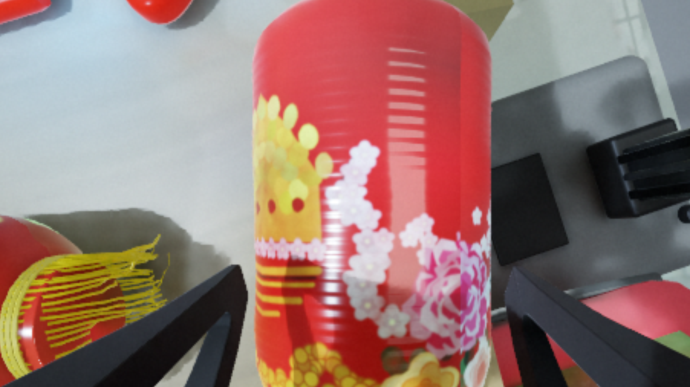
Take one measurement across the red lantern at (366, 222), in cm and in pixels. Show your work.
True size ≈ 9.4 cm
Opposite edges: (254, 222), (491, 222)
Apparent size = 491 − 254 = 237 px
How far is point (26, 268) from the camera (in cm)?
16.6
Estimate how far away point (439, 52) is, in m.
0.128
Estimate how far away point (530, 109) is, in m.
0.773
